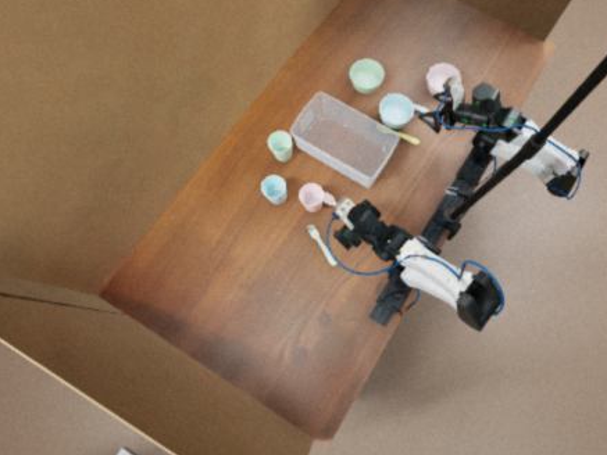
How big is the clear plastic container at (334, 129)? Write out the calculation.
True size ~ 32.3 cm
Edge pixels: (300, 113), (385, 163)
Size in pixels = sqrt((385 - 300)**2 + (163 - 113)**2) = 99 px
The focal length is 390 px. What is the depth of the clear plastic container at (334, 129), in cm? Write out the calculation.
Depth = focal length * true size / size in pixels = 390 * 32.3 / 99 = 127.2 cm
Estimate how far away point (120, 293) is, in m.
1.186
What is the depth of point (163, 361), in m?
0.947
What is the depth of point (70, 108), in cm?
78.6
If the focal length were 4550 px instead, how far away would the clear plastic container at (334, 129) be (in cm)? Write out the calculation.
Depth = focal length * true size / size in pixels = 4550 * 32.3 / 99 = 1484.5 cm
